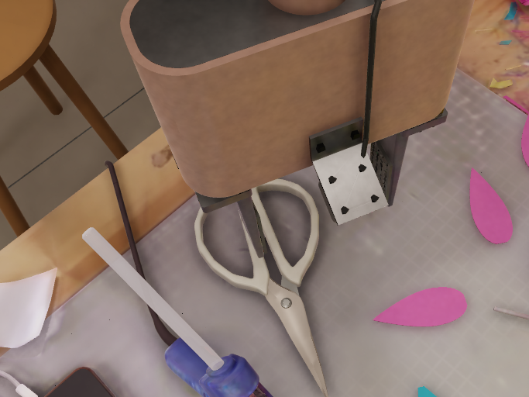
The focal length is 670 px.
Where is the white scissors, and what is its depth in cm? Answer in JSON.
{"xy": [290, 300], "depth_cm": 44.5}
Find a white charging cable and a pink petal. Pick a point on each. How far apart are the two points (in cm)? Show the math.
White charging cable: pixel (21, 391), depth ≈ 41.7 cm
Pink petal: pixel (436, 308), depth ≈ 44.8 cm
Difference in the image plane ≈ 26.9 cm
Depth difference = 44.8 - 41.7 = 3.1 cm
Distance = √(difference in the image plane² + depth difference²) = √(26.9² + 3.1²) = 27.1 cm
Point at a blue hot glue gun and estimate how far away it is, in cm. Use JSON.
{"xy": [233, 381], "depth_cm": 33.2}
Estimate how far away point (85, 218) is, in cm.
48.9
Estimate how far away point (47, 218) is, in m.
0.49
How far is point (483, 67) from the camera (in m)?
0.55
